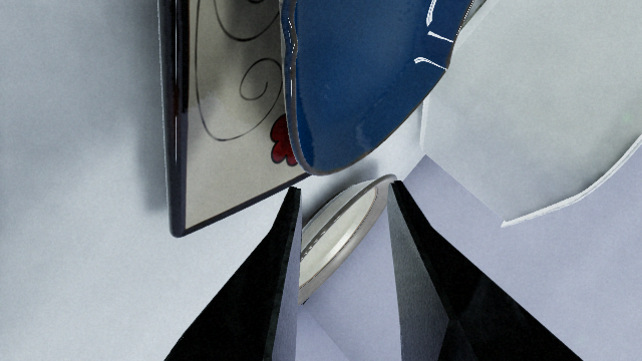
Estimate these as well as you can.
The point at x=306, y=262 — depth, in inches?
around 16.7in

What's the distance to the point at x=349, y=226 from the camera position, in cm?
around 46.9cm

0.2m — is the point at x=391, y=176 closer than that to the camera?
no

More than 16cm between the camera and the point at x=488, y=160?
yes

